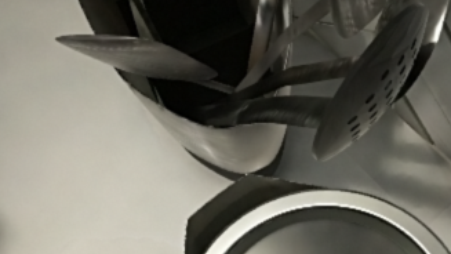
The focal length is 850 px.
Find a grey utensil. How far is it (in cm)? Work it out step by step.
Position in the image: (130, 58)
Endpoints: (55, 37), (217, 73)
Span in pixels = sqrt((217 - 55)^2 + (73 - 37)^2) = 166 px
Real span: about 8.8 cm
Depth = focal length * real span / span in pixels = 850 * 8.8 / 166 = 45.1 cm
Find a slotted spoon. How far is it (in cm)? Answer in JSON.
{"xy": [407, 35], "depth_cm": 29.0}
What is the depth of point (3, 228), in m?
0.618
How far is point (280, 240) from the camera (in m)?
0.358
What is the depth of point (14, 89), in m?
0.656
